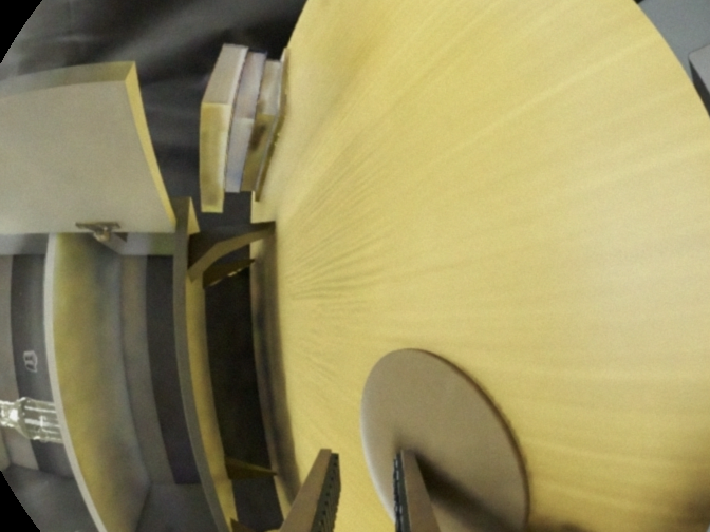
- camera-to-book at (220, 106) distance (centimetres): 29
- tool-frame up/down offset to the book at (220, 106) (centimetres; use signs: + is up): 28
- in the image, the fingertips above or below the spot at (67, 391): below
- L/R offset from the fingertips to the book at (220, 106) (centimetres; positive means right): -19
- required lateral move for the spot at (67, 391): left
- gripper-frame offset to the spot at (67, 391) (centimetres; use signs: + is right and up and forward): -38, -7, 10
